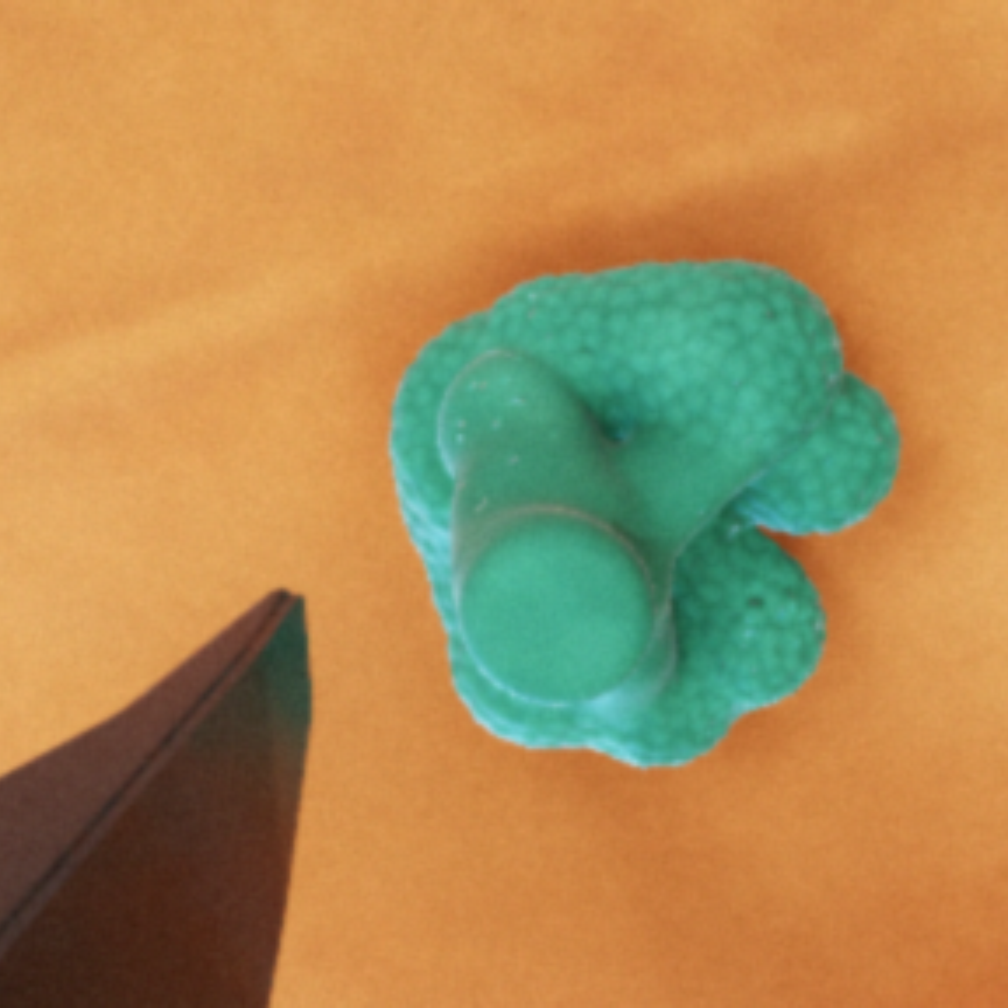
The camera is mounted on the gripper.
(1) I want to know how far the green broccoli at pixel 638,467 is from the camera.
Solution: 16.9 centimetres
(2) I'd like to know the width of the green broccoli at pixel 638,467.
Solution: 5.0 centimetres
